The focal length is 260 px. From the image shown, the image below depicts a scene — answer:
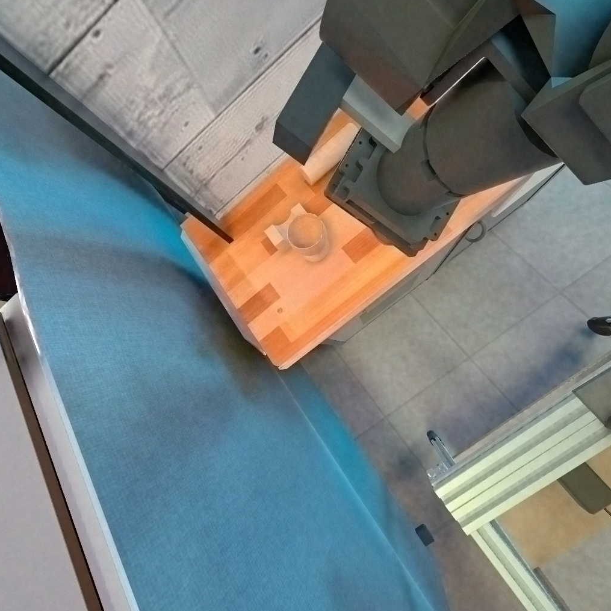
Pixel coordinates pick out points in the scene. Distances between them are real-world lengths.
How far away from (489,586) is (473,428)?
38.6 cm

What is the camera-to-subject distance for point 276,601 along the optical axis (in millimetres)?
221

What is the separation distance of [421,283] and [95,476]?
854mm

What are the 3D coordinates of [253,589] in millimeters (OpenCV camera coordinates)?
(-43, 233, 214)

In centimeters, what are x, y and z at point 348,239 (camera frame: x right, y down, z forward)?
(5.9, -9.1, 35.7)

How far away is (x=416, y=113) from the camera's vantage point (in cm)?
36.0

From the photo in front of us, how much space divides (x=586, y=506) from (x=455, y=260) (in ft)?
2.036

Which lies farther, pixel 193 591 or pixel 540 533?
pixel 540 533

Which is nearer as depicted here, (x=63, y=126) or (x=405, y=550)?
(x=63, y=126)

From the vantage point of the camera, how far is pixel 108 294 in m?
0.304

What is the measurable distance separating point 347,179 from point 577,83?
0.451 feet

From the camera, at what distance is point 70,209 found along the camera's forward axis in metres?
0.354

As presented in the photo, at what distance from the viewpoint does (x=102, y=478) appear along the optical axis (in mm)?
192

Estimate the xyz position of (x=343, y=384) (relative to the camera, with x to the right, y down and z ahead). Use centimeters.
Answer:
(12.4, 25.6, 84.8)

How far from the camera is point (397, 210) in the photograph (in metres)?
0.200

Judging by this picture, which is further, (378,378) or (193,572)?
(378,378)

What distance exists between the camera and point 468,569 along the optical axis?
0.692m

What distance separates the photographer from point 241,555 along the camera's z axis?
0.225 meters

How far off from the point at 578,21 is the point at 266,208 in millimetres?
355

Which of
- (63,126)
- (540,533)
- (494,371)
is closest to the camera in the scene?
(63,126)

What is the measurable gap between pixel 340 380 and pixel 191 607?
2.296 ft

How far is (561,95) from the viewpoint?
0.073m

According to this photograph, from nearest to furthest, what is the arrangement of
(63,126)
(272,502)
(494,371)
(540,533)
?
(272,502)
(63,126)
(540,533)
(494,371)
